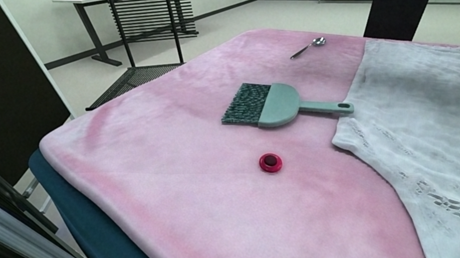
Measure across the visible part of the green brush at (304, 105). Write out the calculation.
Physical span ~ 19.0 cm
Endpoints: (230, 104), (353, 106)
Apparent span = sqrt((353 - 230)**2 + (106 - 104)**2) = 123 px
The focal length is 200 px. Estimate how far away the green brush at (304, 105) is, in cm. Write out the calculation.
Depth = focal length * physical span / apparent span = 200 * 19.0 / 123 = 30.9 cm
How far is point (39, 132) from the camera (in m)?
0.878
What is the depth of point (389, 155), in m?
0.224
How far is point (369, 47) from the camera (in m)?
0.491
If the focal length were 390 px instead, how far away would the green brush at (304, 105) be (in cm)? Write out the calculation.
Depth = focal length * physical span / apparent span = 390 * 19.0 / 123 = 60.2 cm
